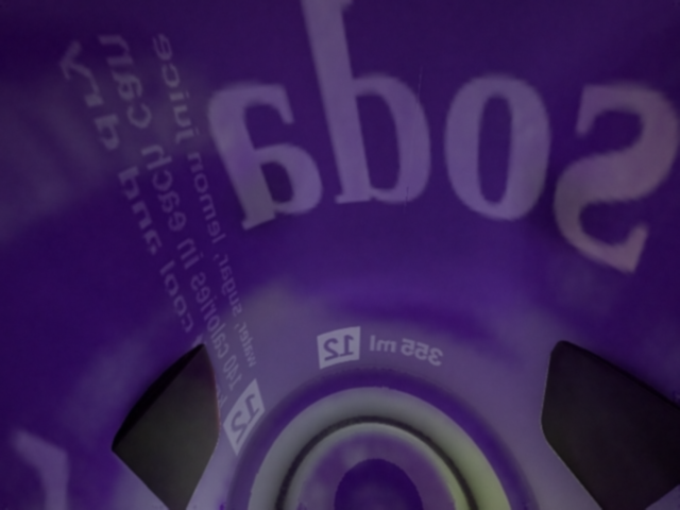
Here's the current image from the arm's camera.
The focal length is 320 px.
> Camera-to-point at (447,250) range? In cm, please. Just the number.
6.7
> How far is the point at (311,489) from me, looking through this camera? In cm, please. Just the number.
7.7
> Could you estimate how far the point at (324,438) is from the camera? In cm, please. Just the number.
9.1
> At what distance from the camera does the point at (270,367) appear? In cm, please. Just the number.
7.7
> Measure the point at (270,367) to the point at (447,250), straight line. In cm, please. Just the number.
4.9
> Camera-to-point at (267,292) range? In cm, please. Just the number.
6.6
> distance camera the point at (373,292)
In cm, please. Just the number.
7.8
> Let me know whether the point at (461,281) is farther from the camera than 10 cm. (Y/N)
N
